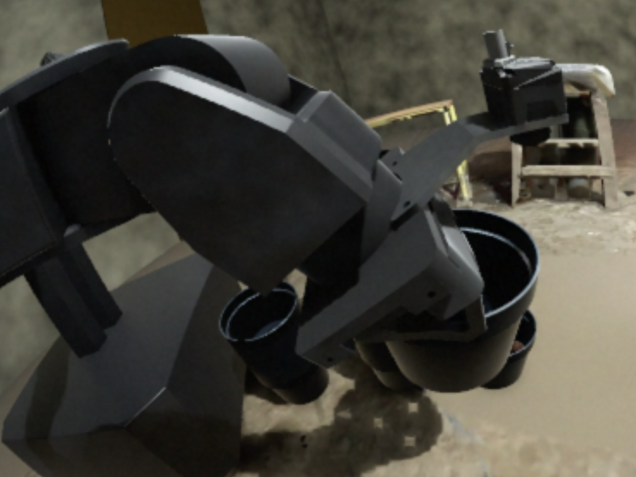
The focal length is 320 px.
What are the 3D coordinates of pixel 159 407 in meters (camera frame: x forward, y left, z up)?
(0.362, 0.231, -0.225)

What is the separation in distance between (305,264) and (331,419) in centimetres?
50.4

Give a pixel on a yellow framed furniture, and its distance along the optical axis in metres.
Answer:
(440, 107), 1.010 metres

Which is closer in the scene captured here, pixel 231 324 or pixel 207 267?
pixel 231 324

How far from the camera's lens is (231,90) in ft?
0.255

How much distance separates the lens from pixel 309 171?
83 mm

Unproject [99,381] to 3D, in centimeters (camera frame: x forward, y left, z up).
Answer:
(43.7, 40.5, -23.8)

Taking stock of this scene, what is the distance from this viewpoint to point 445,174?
3.87 inches

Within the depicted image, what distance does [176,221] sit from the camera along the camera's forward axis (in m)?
0.096

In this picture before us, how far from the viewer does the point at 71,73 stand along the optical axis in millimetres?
85

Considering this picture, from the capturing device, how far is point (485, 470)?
0.315 meters

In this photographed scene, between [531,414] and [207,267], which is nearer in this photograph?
[531,414]

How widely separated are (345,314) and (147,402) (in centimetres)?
40.6

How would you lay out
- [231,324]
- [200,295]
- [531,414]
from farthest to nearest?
[200,295]
[231,324]
[531,414]

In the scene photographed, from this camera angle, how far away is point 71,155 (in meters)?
0.094

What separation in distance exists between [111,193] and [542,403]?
57.7cm

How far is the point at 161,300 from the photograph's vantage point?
0.655 meters

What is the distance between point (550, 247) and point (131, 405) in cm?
101.0
